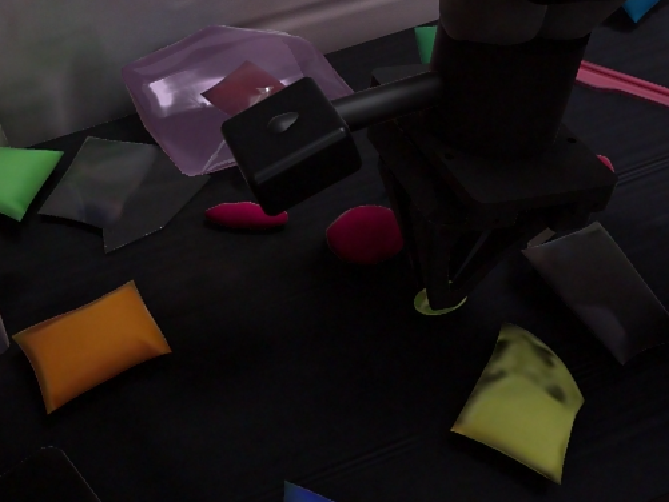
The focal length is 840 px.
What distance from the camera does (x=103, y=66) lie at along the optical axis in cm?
55.4

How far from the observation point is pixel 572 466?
0.37 metres

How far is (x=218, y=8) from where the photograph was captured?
1.836 ft

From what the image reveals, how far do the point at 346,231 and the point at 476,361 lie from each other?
0.10 m

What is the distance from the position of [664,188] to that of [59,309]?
1.133 feet

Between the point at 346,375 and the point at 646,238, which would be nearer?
the point at 346,375

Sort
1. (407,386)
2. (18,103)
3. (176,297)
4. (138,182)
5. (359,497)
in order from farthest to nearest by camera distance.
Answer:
(18,103), (138,182), (176,297), (407,386), (359,497)

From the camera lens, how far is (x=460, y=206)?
0.34 meters

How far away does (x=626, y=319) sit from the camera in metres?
0.40

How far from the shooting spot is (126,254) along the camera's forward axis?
1.584 feet

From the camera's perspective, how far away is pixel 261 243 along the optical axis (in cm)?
48.1

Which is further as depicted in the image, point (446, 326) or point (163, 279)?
point (163, 279)

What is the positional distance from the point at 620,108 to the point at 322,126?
0.985ft

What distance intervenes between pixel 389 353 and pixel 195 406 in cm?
9.9

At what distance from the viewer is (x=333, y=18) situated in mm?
597

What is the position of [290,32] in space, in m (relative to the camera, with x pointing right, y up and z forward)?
(-0.031, 0.152, 0.592)

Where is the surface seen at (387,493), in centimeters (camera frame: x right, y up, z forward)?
(2.3, -10.6, 36.7)
